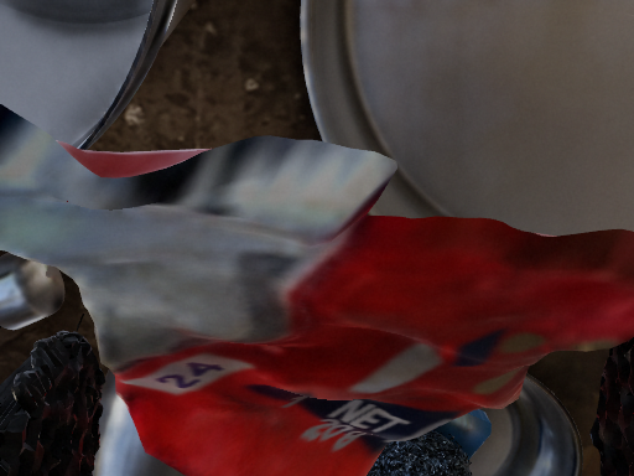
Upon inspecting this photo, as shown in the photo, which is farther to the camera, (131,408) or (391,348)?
(131,408)

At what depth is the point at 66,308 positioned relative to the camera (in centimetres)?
40.2

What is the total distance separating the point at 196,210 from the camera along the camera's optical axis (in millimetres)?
66

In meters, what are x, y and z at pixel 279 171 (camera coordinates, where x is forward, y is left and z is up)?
(0.065, 0.003, 0.006)

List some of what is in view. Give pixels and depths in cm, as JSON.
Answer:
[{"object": "red snack wrapper", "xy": [225, 365], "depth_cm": 12.1}]

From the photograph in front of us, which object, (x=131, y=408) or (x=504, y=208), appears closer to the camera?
(x=131, y=408)

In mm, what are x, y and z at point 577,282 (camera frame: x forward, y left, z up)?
(85, -29, -5)

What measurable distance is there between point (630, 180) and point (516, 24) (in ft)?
0.310

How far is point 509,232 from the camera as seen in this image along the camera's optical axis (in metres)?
0.078

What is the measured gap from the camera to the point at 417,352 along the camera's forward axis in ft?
0.367

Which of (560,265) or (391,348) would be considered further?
(391,348)

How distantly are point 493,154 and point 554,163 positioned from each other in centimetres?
2.8

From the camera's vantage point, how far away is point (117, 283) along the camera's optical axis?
0.290ft

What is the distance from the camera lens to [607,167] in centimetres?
35.0

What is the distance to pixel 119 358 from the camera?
0.114 meters

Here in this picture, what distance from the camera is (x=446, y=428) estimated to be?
397mm

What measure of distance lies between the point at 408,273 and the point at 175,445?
0.079 m

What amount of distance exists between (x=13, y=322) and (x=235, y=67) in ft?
0.539
